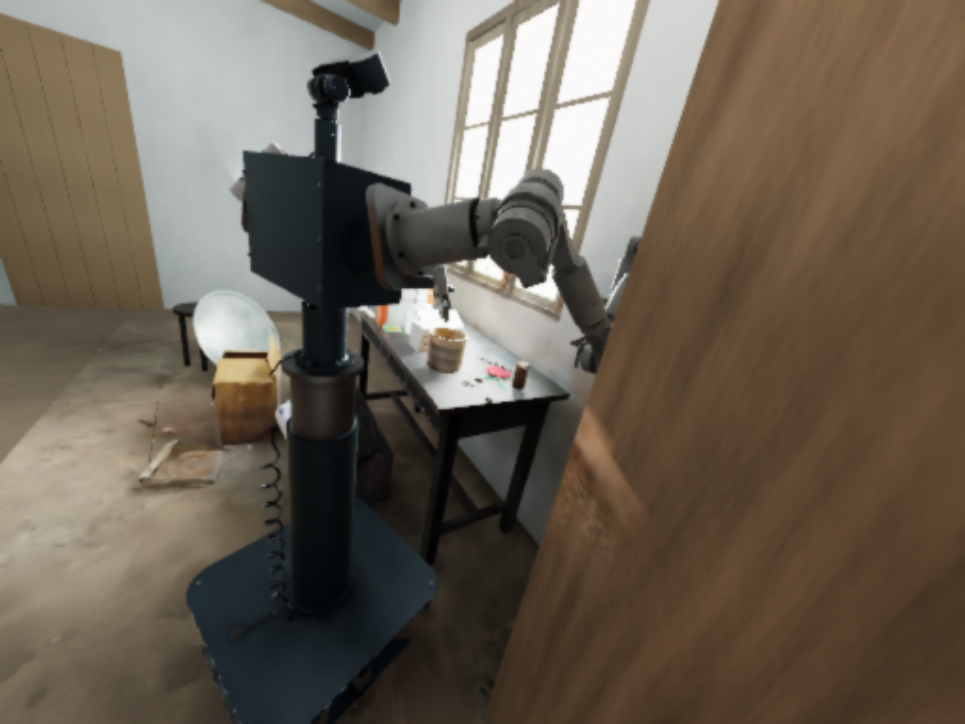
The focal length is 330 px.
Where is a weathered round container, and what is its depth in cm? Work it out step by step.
Location: (441, 353)
Endpoints: (427, 347), (463, 353)
Size in the image = sqrt((463 - 427)^2 + (353 - 347)^2) = 36 px
Actual size: about 13.1 cm
Depth = focal length * actual size / size in the image = 330 * 13.1 / 36 = 120.1 cm
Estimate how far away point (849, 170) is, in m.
0.335
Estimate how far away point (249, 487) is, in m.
1.556
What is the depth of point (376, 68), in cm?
52.4
